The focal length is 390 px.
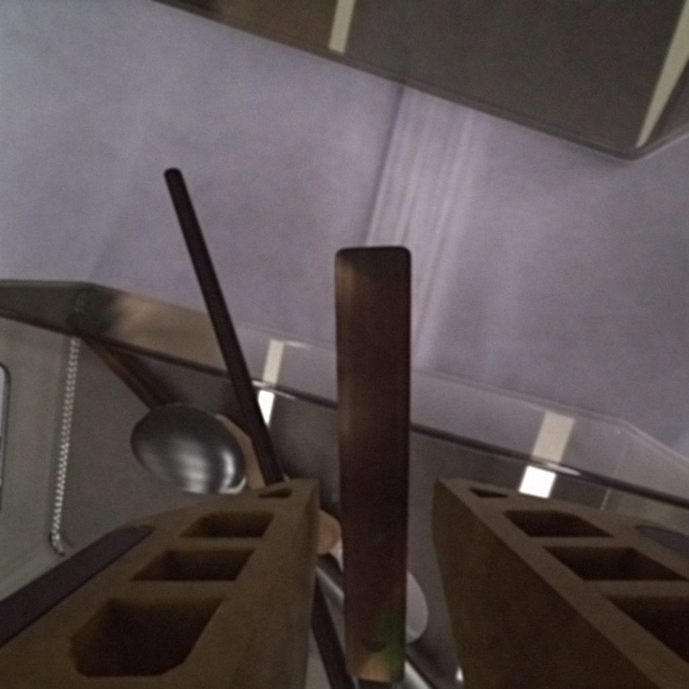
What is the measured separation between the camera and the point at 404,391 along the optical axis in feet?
0.27

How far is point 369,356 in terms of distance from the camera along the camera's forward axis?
0.08 meters

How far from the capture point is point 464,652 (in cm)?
6.5

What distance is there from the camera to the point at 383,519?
8.5 centimetres

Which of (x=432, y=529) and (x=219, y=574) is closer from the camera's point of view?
(x=219, y=574)

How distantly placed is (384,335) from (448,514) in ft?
0.12

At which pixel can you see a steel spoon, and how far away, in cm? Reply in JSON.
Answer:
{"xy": [163, 451], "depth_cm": 16.0}

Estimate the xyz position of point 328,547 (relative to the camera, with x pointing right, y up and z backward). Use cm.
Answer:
(-0.7, -8.7, -16.8)

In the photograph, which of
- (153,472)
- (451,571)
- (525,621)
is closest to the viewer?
(525,621)

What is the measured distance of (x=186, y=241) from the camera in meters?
0.09

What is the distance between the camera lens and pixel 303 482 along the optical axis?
77 mm

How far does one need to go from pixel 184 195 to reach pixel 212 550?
0.250ft

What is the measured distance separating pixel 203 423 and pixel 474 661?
12.5 cm

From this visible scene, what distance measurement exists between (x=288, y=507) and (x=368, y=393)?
29 mm

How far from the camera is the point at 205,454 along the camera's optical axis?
165 millimetres

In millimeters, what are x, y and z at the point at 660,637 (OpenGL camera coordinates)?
(31, -29, -39)

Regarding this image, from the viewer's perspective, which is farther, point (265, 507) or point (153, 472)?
point (153, 472)

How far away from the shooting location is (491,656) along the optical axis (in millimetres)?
54

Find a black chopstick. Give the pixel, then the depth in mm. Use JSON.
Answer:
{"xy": [183, 203], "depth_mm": 91}
